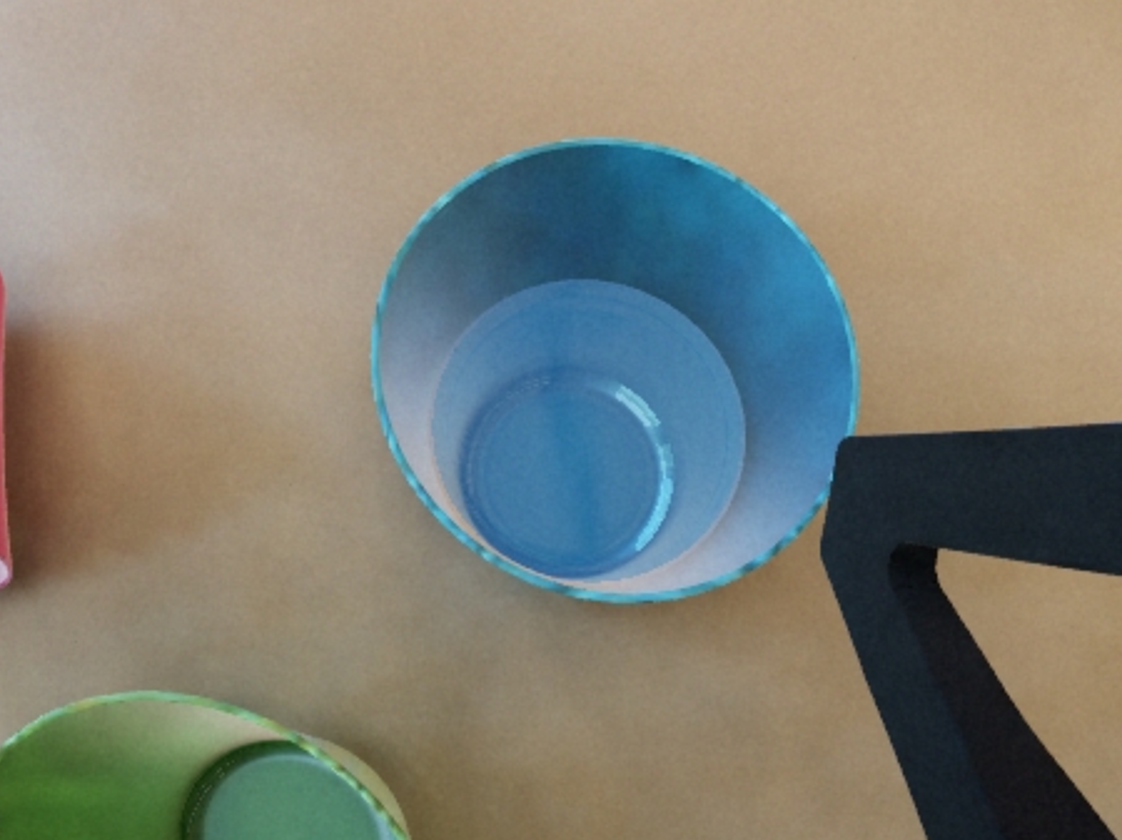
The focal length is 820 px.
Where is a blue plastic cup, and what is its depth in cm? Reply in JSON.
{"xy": [699, 352], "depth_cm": 16.7}
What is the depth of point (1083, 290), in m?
0.218
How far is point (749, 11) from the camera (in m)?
0.266
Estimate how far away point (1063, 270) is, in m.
0.221
